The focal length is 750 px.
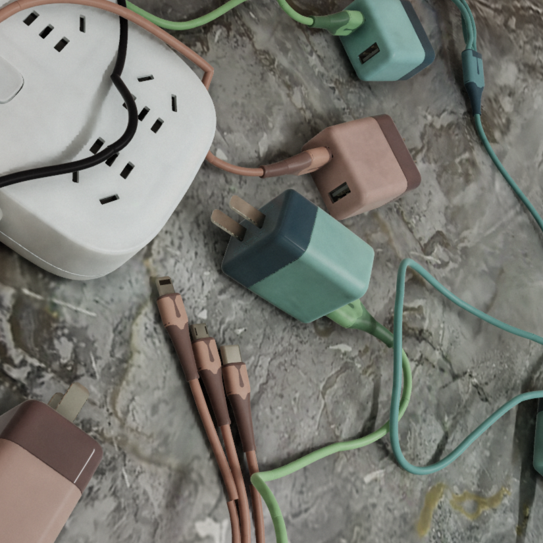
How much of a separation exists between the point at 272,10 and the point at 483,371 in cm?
21.4

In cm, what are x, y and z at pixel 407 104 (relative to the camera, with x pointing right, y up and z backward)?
(7.8, 9.5, -43.0)

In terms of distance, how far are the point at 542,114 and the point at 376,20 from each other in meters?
0.203

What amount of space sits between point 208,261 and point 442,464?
13.8 cm

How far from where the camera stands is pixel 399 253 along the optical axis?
0.376m

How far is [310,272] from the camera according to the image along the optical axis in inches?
11.10

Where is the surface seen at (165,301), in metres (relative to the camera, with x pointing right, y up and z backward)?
(-0.039, -0.011, -0.271)

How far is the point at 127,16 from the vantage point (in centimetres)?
26.6

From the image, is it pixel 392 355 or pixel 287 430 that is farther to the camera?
pixel 392 355

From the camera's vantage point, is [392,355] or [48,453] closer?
[48,453]

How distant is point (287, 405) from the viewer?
0.971 ft

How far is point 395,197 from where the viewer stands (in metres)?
0.364

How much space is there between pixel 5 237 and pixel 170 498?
10.2 cm

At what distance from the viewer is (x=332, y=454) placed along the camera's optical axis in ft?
0.988

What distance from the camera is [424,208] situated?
1.321 feet

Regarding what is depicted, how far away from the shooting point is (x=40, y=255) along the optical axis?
0.783 ft

